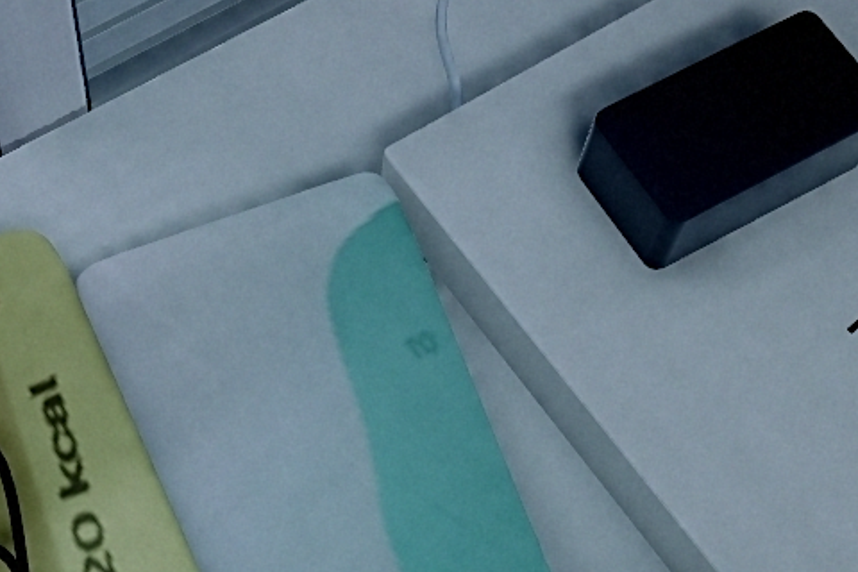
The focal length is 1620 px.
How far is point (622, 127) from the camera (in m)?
0.508
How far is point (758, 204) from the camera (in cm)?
52.2
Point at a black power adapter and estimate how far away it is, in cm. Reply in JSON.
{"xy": [737, 118], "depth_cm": 51.1}
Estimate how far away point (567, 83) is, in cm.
55.6
